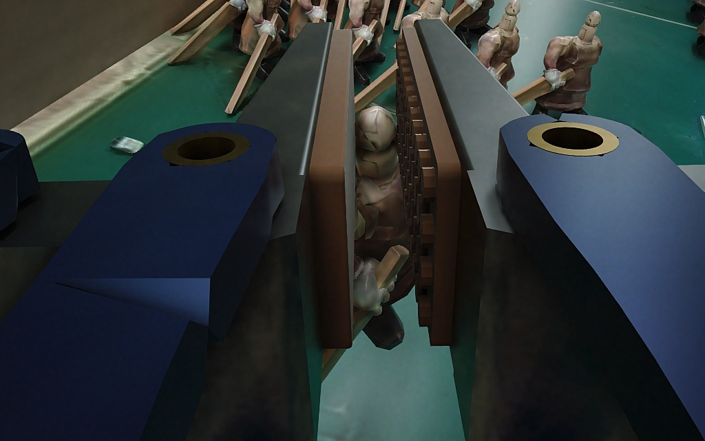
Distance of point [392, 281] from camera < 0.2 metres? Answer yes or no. Yes
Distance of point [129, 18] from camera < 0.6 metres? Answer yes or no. Yes
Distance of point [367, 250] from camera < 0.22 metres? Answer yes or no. Yes
